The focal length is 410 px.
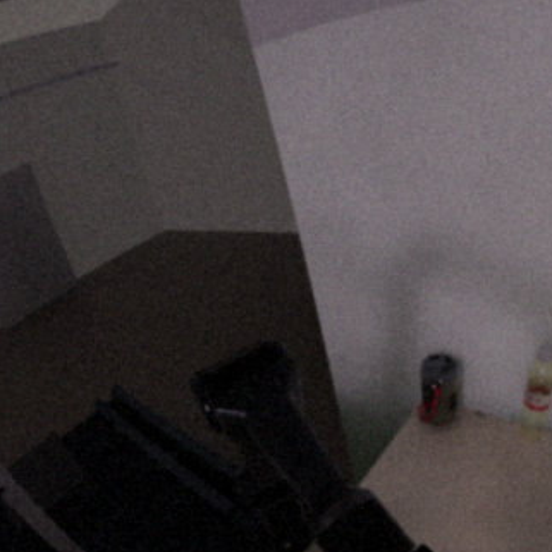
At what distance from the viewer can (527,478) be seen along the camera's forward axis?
598mm

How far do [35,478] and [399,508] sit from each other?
847 mm

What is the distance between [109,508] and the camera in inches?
30.58

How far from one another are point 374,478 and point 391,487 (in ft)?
0.135

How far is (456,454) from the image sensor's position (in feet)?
2.314

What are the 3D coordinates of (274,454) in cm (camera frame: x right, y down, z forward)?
(-0.2, 13.8, 29.8)

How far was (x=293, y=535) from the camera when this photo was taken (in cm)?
58.7

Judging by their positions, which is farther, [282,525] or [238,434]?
[282,525]

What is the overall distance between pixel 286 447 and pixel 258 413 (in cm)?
3.9

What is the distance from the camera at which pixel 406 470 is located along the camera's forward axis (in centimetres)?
70.9

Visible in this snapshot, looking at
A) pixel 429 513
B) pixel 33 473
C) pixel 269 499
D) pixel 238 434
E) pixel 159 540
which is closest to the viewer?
pixel 238 434

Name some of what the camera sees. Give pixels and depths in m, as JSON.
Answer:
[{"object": "grey cylindrical container", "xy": [432, 399], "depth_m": 0.762}, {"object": "drink bottle", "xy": [542, 389], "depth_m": 0.602}]

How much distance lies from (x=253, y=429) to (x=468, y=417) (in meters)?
0.663

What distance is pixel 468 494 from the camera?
2.017 ft

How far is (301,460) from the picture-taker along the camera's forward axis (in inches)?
11.34

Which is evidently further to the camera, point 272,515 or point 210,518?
point 210,518

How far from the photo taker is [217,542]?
2.113 feet

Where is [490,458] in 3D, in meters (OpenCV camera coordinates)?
(0.421, 0.344, 0.670)
